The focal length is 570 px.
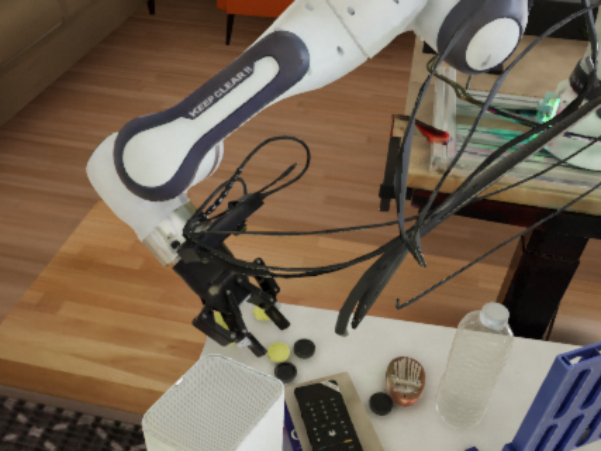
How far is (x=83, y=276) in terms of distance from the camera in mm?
1776

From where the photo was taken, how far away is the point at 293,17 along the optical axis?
2.144ft

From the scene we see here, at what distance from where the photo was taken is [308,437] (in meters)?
0.670

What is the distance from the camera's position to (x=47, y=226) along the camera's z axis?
195.1 cm

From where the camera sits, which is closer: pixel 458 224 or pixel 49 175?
pixel 458 224

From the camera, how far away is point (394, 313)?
1.706 metres

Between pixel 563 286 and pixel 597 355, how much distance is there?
1.984ft

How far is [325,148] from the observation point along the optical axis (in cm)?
237.9

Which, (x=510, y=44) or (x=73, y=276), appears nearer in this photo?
(x=510, y=44)

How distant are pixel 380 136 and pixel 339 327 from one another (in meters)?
1.987

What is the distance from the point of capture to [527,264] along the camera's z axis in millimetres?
1087

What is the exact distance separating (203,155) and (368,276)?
0.237 metres

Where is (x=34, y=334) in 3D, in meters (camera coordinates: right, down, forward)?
(-0.745, 0.306, 1.601)

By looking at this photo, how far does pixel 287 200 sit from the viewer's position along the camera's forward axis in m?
2.103

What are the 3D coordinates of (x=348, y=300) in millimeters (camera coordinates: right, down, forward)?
(47, 74, 563)

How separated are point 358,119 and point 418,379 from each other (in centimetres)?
192.5
